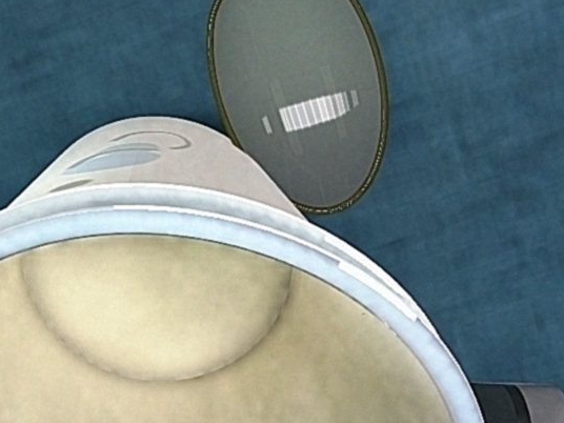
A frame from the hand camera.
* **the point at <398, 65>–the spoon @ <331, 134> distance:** 18 mm.
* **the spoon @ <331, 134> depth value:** 161 mm.
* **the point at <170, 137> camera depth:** 133 mm.
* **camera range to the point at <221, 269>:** 159 mm.
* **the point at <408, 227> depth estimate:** 173 mm.
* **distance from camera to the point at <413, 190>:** 171 mm.
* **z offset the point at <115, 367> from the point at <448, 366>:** 81 mm.
